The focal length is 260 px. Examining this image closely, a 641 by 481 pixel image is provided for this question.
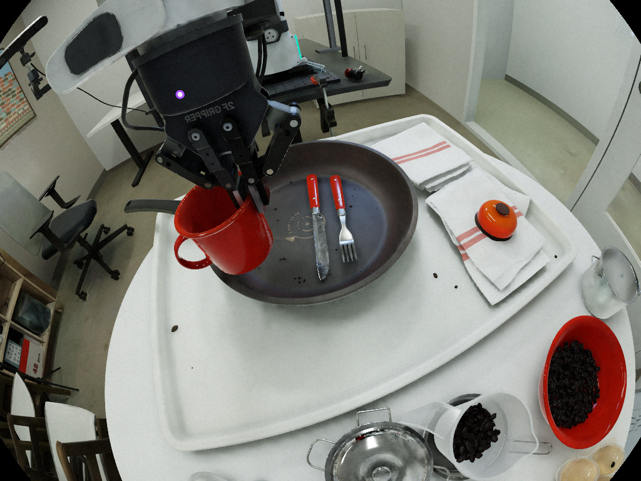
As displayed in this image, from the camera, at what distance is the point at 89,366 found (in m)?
1.008

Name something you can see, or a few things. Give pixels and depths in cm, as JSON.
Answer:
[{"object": "red striped napkin", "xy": [507, 258], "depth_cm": 29.4}, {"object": "red handled cutlery", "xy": [338, 193], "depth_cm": 41.8}, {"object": "translucent plastic cup", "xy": [444, 414], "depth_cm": 16.1}, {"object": "steel container", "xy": [607, 294], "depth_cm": 19.4}, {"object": "red bowl", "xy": [591, 333], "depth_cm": 18.6}, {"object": "red mug", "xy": [241, 228], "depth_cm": 23.1}]

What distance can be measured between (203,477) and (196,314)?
0.736 ft

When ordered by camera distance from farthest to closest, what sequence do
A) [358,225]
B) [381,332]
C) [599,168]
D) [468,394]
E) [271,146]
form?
[599,168], [358,225], [381,332], [468,394], [271,146]

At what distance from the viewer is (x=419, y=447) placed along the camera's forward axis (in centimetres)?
17.0

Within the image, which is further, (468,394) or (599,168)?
(599,168)

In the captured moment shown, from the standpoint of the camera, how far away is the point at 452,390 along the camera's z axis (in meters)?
0.233

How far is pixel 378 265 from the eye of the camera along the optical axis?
32.8cm

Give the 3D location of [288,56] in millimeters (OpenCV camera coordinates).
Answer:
(-85, -493, 569)

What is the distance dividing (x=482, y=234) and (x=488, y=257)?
3.8 cm

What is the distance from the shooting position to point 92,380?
3.129 ft

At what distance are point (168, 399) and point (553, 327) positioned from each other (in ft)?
1.700

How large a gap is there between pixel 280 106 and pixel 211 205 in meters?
0.159

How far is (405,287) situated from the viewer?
0.317 metres

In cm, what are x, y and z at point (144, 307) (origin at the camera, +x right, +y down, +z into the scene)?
(-29.7, 11.3, 35.7)

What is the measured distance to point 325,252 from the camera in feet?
1.176

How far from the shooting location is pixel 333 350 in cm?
28.3

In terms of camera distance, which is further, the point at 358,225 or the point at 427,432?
the point at 358,225
